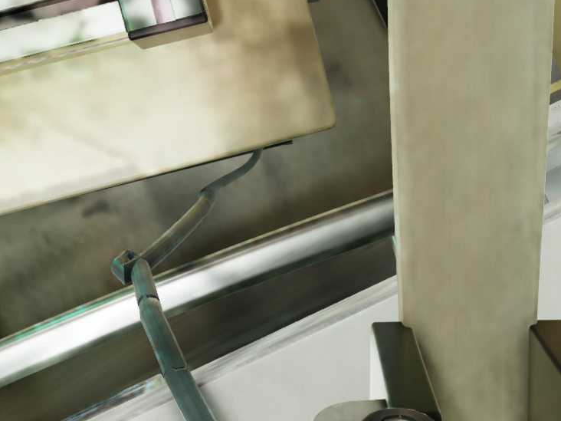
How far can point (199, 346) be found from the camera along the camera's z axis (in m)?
0.522

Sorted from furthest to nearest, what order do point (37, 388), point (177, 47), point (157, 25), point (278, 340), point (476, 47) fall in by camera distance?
point (37, 388) > point (177, 47) > point (157, 25) > point (278, 340) > point (476, 47)

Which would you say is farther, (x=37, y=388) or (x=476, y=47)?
(x=37, y=388)

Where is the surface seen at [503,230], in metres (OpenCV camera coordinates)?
(0.039, 0.004, 0.159)

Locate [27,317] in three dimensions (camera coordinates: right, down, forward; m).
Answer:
(-0.331, 0.141, 1.189)

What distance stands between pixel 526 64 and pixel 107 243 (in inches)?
41.94

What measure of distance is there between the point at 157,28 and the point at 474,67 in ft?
0.941

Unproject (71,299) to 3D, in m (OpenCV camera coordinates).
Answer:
(-0.274, 0.117, 1.187)

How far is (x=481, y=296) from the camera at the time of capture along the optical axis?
0.160 m

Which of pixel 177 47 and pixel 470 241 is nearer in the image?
pixel 470 241

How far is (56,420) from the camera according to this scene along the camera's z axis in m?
0.505

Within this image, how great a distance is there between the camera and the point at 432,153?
6.19 inches

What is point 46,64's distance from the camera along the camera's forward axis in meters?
0.456

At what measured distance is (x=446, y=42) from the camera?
155mm

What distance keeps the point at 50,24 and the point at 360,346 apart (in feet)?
0.779

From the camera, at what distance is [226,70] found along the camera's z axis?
0.460m

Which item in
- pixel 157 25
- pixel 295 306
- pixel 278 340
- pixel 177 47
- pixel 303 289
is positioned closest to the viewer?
pixel 278 340

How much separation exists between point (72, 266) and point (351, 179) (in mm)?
383

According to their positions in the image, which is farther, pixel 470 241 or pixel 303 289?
pixel 303 289

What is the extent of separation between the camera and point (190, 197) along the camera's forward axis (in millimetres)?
1181

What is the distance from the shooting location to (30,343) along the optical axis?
1.200ft

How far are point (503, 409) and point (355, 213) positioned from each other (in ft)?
0.669
